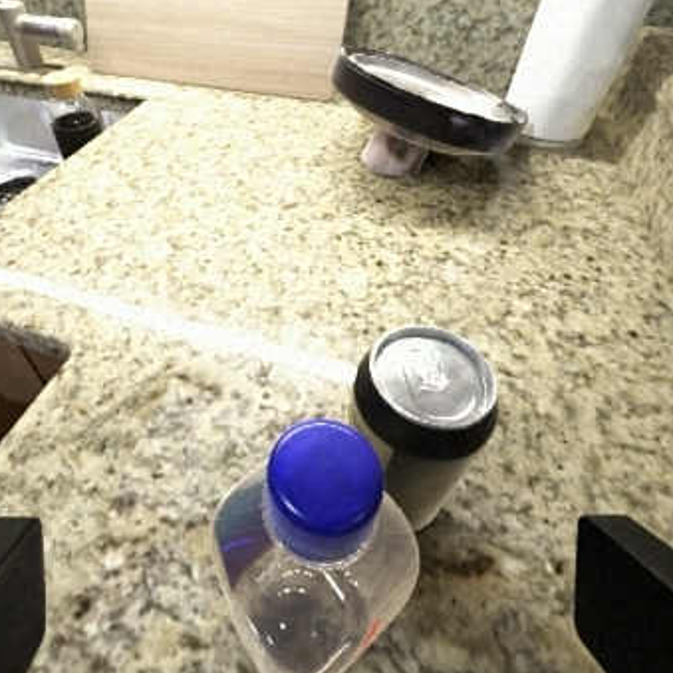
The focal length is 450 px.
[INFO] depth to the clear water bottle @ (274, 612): 14 centimetres.
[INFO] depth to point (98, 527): 27 centimetres.
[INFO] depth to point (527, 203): 54 centimetres.
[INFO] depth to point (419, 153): 54 centimetres.
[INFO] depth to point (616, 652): 8 centimetres.
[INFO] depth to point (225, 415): 32 centimetres.
